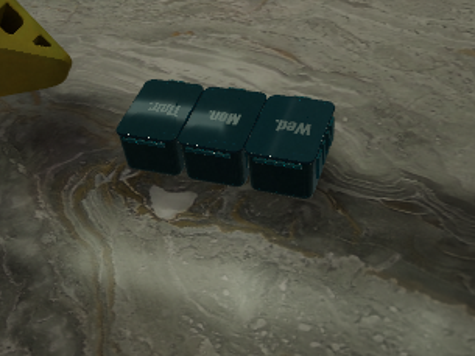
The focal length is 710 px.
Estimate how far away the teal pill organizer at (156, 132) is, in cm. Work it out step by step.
Actual span ≈ 8.8 cm
Edges: (124, 116), (328, 152)
Span in pixels = √((328 - 124)² + (152 - 116)²) = 207 px
Depth = focal length · actual span / span in pixels = 710 · 8.8 / 207 = 30.2 cm
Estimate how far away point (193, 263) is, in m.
0.278
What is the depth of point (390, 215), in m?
0.279
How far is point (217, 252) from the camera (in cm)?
28.0
